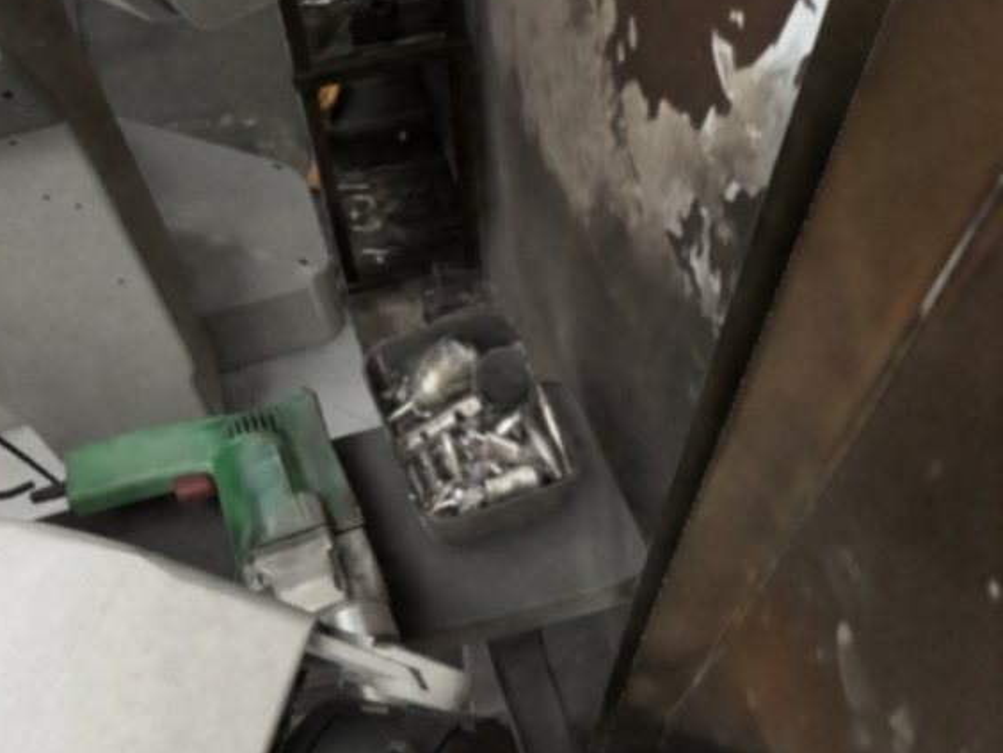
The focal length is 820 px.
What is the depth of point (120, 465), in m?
0.564
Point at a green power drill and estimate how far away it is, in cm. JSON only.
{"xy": [331, 572], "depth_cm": 48.3}
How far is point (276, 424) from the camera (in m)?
0.564
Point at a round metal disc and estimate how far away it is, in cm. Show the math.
Location: (498, 387)
Edges: (483, 356), (524, 396)
Size in pixels = sqrt((524 - 483)^2 + (396 - 356)^2) = 57 px
Actual size ≈ 4.1 cm
Depth = focal length * actual size / size in pixels = 820 * 4.1 / 57 = 59.0 cm
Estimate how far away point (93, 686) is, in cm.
22.2
